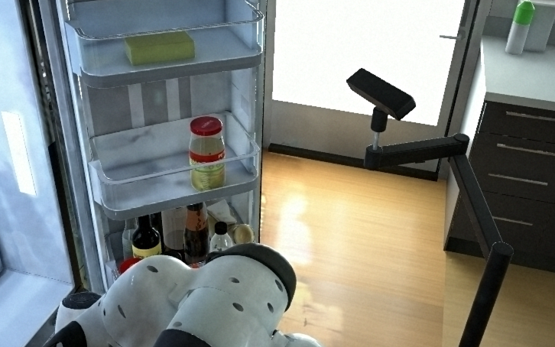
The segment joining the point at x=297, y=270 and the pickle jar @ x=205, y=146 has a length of 1.70 meters.
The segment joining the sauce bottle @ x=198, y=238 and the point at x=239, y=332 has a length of 0.70 meters.
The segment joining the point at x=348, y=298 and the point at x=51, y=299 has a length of 1.54 meters.
